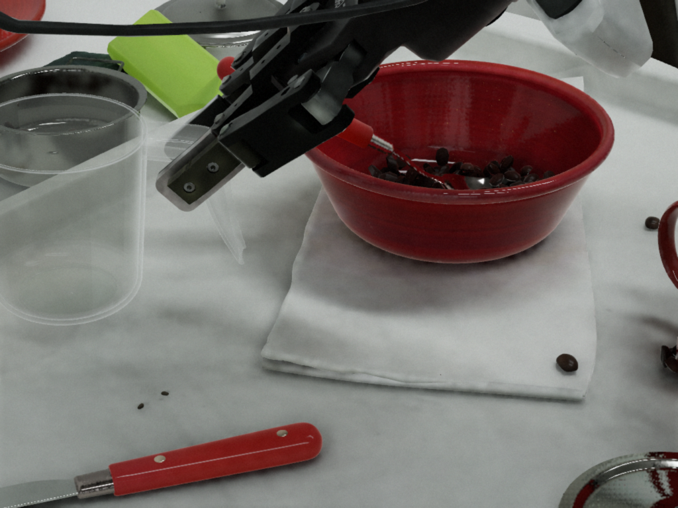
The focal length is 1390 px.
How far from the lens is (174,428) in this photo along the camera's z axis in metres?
0.581

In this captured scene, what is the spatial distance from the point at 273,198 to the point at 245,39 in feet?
0.604

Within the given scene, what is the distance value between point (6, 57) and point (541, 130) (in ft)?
1.297

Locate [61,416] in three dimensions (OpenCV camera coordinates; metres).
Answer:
(-0.118, 0.069, 0.588)

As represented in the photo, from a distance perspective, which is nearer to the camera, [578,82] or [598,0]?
[598,0]

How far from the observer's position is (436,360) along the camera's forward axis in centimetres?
61.8

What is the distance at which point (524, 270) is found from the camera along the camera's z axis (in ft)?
2.262

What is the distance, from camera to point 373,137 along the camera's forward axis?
0.711 meters

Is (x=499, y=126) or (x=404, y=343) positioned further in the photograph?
(x=499, y=126)

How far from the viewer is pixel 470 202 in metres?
0.637

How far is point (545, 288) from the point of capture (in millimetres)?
674

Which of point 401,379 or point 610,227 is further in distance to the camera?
point 610,227

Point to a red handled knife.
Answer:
(290, 448)

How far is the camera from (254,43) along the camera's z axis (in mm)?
637

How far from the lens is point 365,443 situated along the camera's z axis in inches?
22.59

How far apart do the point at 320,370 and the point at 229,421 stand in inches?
1.95

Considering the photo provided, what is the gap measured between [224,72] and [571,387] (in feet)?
0.760

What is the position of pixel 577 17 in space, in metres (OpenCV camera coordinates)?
(0.087, -0.086, 0.506)
